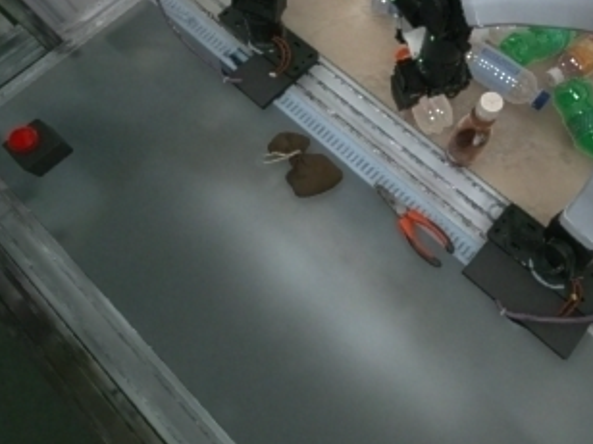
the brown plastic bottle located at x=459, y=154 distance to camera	23.0 inches.
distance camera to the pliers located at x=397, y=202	24.4 inches.
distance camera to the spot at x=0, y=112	30.6 inches.
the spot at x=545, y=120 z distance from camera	24.6 inches.
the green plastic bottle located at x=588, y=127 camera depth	21.9 inches.
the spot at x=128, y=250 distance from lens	26.7 inches.
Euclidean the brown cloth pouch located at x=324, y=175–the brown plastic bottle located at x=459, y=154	8.4 inches.
